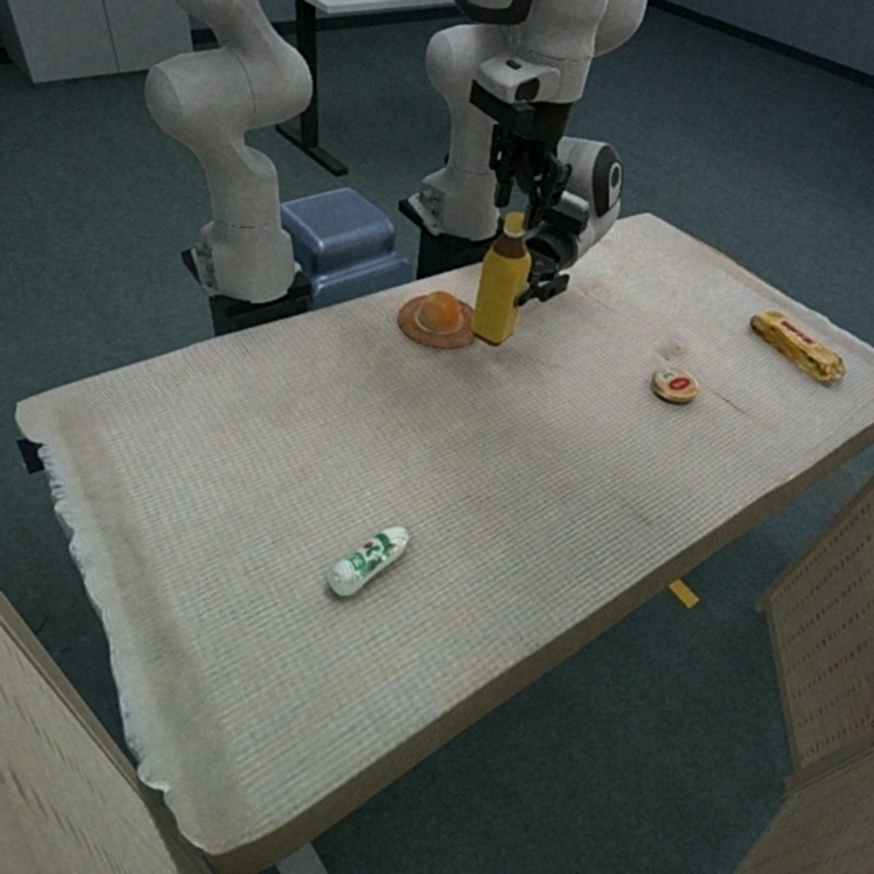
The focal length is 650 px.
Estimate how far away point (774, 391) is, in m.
1.18
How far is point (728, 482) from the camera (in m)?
1.01
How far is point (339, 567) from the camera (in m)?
0.79
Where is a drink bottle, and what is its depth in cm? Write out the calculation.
Position in the image: (495, 282)
Endpoints: (479, 281), (519, 291)
Size in pixels = √((519 − 479)² + (291 − 281)²) = 41 px
Actual size ≈ 6.2 cm
Depth = focal length × actual size / size in pixels = 650 × 6.2 / 41 = 98.3 cm
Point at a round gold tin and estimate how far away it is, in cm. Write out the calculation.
Position in the image: (672, 389)
Endpoints: (651, 378), (696, 393)
Size in pixels = √((696 − 651)² + (393 − 378)²) = 47 px
Actual size ≈ 7.8 cm
Depth = focal length × actual size / size in pixels = 650 × 7.8 / 47 = 107.9 cm
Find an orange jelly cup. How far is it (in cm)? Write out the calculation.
Position in the image: (434, 317)
Endpoints: (424, 299), (456, 330)
Size in pixels = √((456 − 424)² + (330 − 299)²) = 45 px
Actual size ≈ 8.0 cm
Depth = focal length × actual size / size in pixels = 650 × 8.0 / 45 = 115.6 cm
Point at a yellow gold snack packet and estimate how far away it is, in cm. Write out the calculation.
Position in the image: (781, 333)
Endpoints: (755, 315), (840, 376)
Size in pixels = √((840 − 755)² + (376 − 315)²) = 105 px
Actual size ≈ 19.1 cm
Depth = focal length × actual size / size in pixels = 650 × 19.1 / 105 = 118.2 cm
